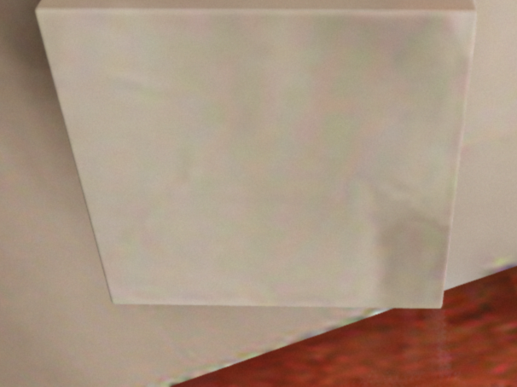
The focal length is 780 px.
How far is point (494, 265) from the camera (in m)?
0.217
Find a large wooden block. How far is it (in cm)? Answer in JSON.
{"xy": [241, 139], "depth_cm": 11.6}
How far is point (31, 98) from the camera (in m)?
0.186
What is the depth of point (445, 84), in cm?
10.9
